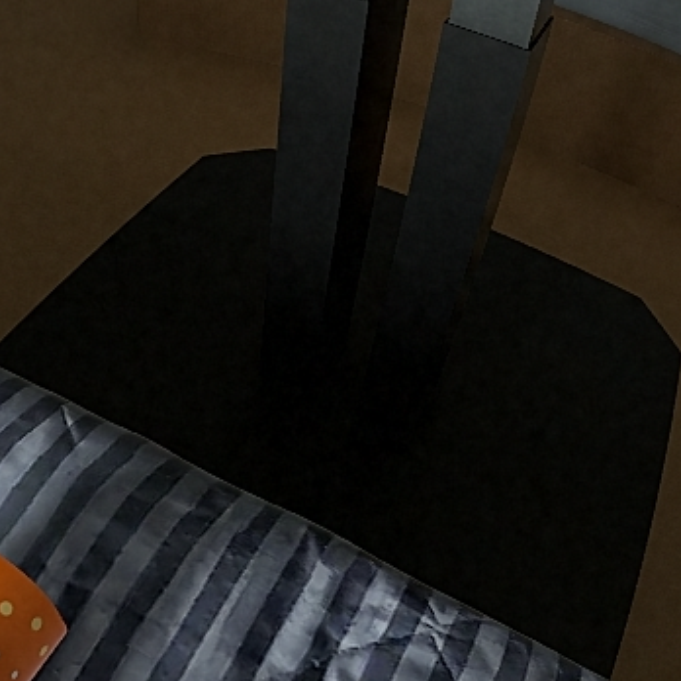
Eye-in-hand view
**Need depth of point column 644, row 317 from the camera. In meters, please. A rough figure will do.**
0.80

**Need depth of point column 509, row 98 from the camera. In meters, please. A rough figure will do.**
0.40

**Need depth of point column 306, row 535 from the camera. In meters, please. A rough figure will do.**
0.26

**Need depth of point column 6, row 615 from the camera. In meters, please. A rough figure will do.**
0.17

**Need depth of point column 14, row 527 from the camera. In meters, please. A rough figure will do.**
0.24

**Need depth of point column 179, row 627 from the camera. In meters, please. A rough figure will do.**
0.22

